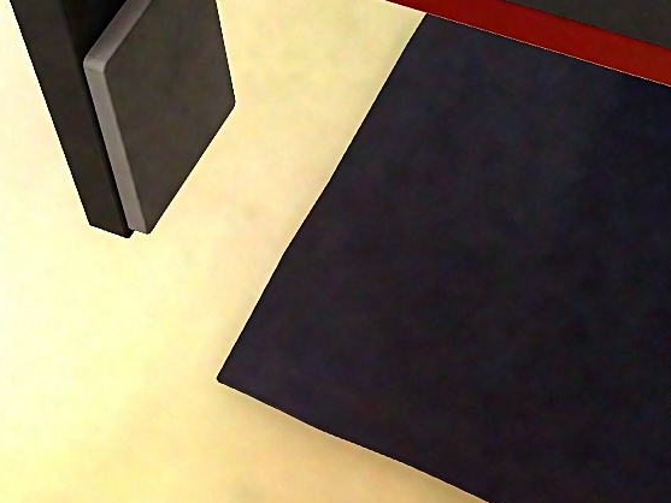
1. How much deeper does point <265, 383> sit in the image than point <122, 77>?
9.8 cm
2. Nearer to camera: point <217, 46>, or point <369, 113>?
point <217, 46>
3. Depth reading at point <347, 153>?
38.1 cm
4. What distance is there between point <499, 418> and point <265, 383>?
4.3 cm
5. I want to know how far point <499, 418> is from the camera.
35.0 cm
6. depth from camera for point <560, 190>
36.9 cm
